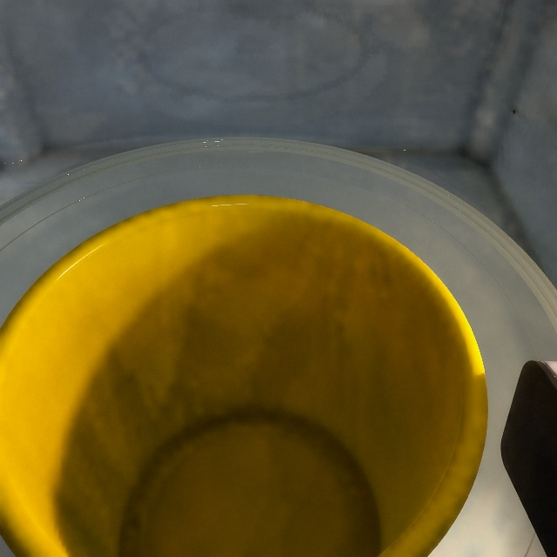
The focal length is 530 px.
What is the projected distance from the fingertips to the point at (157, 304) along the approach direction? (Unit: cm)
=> Looks like 2.7 centimetres.
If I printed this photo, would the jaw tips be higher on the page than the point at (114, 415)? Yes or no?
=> Yes.
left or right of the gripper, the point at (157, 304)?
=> Left, as far as I can tell.
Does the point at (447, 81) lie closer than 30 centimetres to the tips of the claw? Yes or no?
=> yes
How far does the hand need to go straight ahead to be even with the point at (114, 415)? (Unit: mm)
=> 20 millimetres ahead.
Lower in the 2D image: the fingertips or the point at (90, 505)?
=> The point at (90, 505) is lower in the 2D image.
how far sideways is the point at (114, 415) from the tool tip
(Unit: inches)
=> I'd say 1.4 inches left.
